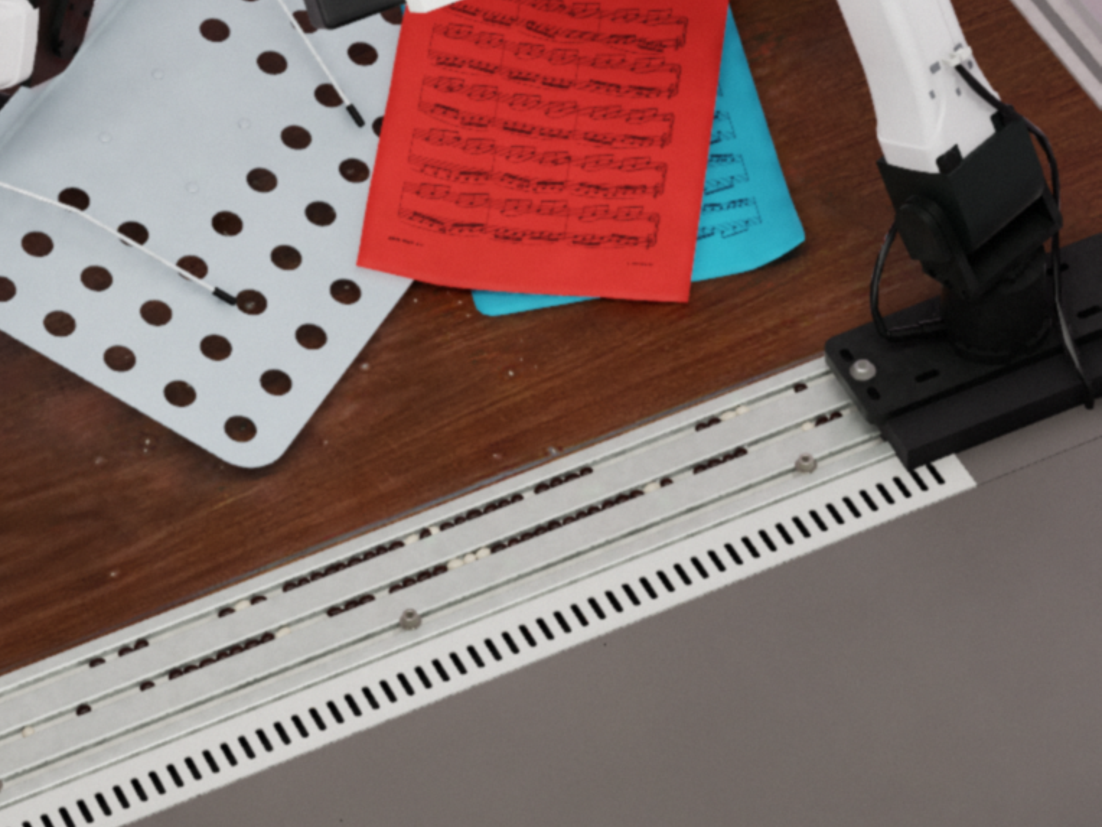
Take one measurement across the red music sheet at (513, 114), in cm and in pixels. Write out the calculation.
Physical size ~ 20.7 cm
Endpoints: (388, 98), (709, 141)
Size in the image = sqrt((709 - 388)**2 + (141 - 98)**2) = 324 px
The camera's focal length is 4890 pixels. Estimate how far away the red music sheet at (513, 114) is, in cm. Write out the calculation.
Depth = focal length * physical size / size in the image = 4890 * 20.7 / 324 = 312.4 cm
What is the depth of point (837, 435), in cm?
294.4
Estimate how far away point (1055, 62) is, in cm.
314.5
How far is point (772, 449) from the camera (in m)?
2.941
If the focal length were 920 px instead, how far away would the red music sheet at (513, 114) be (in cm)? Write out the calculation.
Depth = focal length * physical size / size in the image = 920 * 20.7 / 324 = 58.8 cm
